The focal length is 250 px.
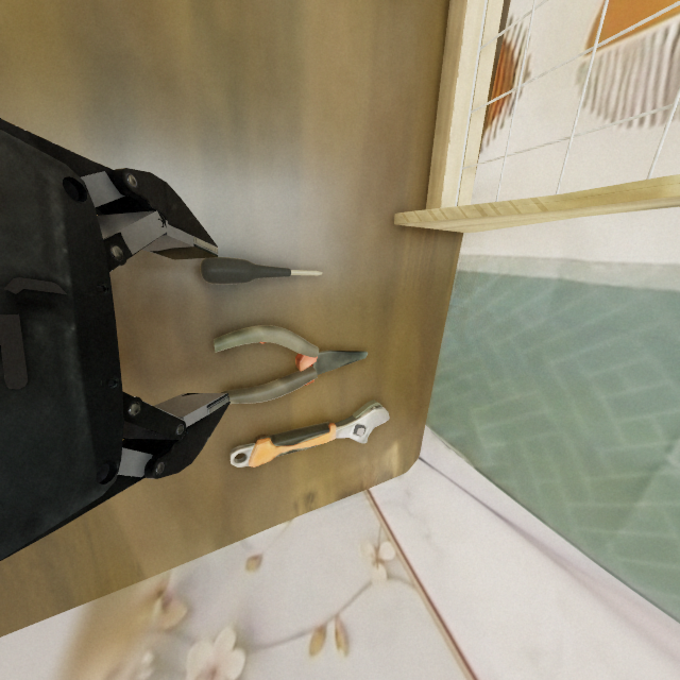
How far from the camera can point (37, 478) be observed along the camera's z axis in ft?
0.17

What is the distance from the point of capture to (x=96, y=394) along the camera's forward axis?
0.06 m

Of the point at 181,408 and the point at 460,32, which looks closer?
the point at 181,408

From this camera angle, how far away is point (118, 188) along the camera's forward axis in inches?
3.53

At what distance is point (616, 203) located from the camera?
16.0 cm

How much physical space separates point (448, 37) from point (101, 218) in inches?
13.54

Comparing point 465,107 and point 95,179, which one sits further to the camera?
point 465,107

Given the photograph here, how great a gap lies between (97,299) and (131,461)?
62 millimetres

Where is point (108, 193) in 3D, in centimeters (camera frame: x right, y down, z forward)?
(-7.8, -4.9, 8.6)

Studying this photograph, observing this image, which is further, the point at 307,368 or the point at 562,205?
the point at 307,368

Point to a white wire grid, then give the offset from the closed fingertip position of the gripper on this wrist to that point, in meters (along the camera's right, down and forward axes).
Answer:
[655, 159], offset (0.275, -0.103, 0.002)

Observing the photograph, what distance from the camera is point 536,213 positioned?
19.6cm

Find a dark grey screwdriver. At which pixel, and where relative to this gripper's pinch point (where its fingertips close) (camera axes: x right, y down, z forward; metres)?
(238,272), offset (-0.002, -0.046, 0.048)

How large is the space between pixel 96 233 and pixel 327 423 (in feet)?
0.93

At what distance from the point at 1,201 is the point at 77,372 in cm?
3.6

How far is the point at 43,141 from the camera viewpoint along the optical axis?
69mm

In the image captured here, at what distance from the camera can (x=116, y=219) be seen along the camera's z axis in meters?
0.10

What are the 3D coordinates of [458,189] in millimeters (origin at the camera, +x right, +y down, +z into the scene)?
(129, -164, 277)

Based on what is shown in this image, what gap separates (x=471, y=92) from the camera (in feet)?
0.83

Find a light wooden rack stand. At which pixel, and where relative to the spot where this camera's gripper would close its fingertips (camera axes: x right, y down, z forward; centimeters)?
(457, 32), offset (18.8, -27.6, 8.0)
